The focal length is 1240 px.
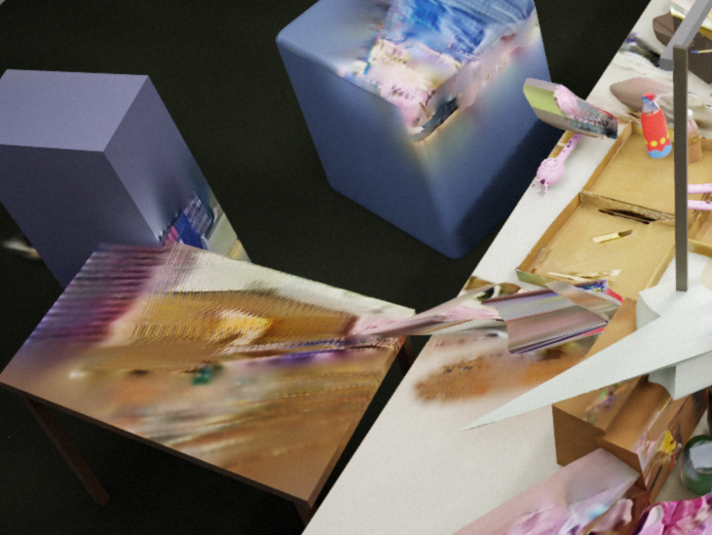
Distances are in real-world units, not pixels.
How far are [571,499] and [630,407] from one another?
0.264 metres

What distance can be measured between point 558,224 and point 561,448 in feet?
2.797

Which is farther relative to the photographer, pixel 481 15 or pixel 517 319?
pixel 481 15

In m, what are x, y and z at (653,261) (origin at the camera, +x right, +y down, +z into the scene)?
(0.860, -0.017, 3.589)

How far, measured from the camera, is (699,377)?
9.452ft

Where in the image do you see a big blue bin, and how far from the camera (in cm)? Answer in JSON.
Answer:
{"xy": [455, 47], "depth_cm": 448.9}

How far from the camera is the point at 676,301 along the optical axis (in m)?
3.020

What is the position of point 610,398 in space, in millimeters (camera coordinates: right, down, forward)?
(612, 314, 2974)

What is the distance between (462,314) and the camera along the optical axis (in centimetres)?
353.9

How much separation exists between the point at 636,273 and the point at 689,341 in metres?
0.682

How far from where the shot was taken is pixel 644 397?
2.988 m

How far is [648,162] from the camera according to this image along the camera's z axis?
12.665 ft

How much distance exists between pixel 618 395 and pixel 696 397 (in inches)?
10.73

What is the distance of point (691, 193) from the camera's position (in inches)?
142.95

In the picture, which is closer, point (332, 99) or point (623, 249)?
point (623, 249)

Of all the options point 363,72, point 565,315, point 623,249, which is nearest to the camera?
point 565,315

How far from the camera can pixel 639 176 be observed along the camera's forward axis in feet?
12.555

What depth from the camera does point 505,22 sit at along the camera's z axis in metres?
4.523
